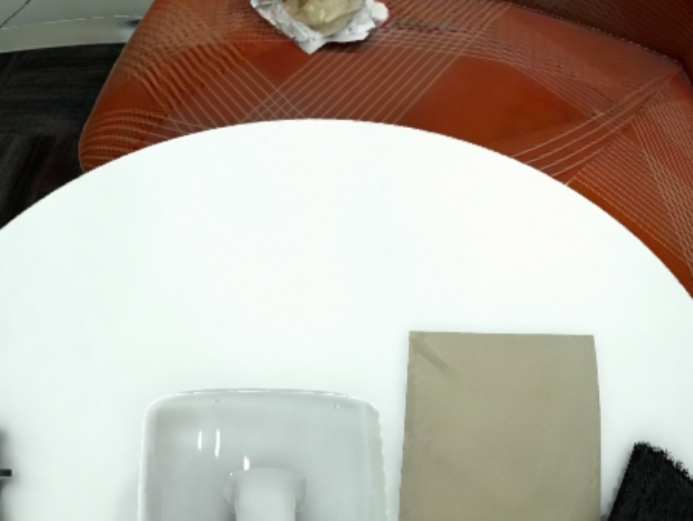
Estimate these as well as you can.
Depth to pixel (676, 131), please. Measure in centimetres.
Somewhere near 70.6 cm.
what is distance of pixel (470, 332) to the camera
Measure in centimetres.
21.9 cm or so.
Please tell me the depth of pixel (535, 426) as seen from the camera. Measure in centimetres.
Close to 20.3 cm.
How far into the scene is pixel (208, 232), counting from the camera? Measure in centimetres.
Roughly 23.0 cm from the viewpoint.
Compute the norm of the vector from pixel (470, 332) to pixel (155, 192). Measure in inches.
Looks like 7.1 in.
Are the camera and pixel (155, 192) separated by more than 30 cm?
no
